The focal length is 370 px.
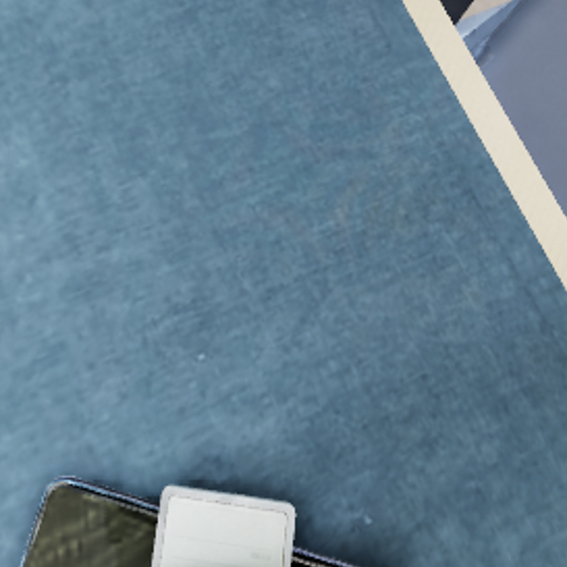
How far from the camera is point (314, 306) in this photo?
7.28 inches

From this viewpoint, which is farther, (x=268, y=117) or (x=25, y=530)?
(x=268, y=117)

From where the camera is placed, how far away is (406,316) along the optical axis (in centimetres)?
19.3

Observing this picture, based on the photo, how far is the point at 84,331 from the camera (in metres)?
0.159

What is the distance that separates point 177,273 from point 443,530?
0.167m

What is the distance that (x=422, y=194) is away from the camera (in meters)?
0.208

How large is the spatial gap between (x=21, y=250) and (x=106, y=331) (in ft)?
0.192

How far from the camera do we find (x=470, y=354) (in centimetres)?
19.6

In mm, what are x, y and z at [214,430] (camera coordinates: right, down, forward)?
(-34, 69, 163)

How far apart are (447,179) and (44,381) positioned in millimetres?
221

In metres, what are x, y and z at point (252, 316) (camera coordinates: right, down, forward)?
(-0.018, 0.017, 0.177)

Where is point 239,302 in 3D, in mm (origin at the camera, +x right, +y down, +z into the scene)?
(-24, 10, 178)

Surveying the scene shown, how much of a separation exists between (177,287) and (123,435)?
0.073 m

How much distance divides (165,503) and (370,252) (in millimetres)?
148

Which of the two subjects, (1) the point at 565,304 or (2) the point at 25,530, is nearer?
(2) the point at 25,530

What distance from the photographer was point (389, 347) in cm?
18.8

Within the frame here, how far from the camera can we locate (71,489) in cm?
13.7

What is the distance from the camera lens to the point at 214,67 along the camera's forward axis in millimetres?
200

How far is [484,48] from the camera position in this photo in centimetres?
37.3

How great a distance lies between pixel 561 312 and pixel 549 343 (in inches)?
0.66
